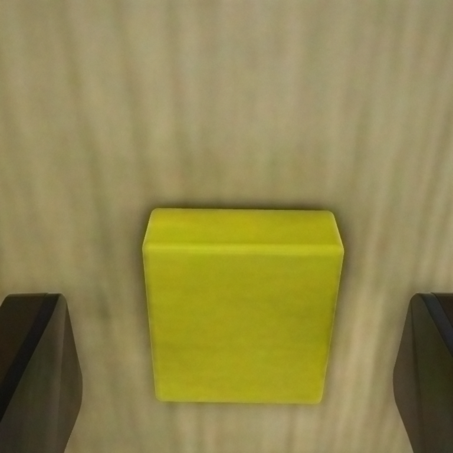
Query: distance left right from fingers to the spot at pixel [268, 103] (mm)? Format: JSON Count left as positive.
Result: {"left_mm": -4}
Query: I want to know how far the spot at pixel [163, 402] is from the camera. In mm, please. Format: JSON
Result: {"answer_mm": 107}
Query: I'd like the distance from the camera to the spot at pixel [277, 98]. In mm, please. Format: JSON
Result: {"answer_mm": 74}
